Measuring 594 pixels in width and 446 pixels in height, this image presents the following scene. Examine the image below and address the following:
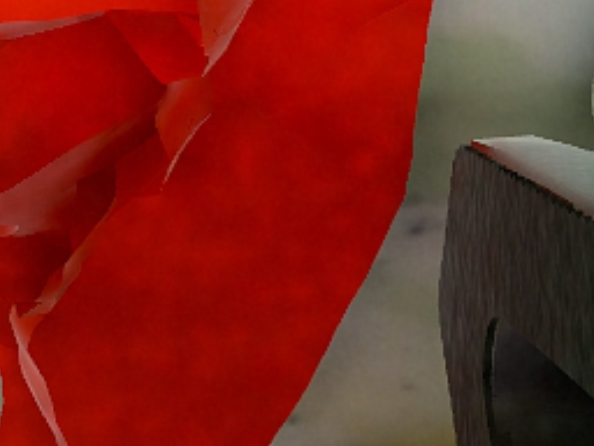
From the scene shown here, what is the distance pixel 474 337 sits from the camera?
86 millimetres

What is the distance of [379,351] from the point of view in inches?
5.57

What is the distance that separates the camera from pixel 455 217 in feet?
0.299

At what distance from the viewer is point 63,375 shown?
0.391 ft

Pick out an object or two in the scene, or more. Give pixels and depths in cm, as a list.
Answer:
- red paper scrap [244,49]: 10.5 cm

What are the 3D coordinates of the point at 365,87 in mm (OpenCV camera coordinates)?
(5, -10, 108)

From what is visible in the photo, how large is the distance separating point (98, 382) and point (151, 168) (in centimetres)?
2.1

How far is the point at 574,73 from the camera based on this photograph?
11.9 centimetres

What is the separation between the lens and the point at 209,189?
111mm

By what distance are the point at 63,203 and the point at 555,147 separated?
0.047 metres

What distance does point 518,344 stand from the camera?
8.3 cm

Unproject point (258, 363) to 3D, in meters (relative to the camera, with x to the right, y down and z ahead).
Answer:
(-0.003, 0.012, 0.125)

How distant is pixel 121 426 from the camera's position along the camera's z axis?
0.410ft
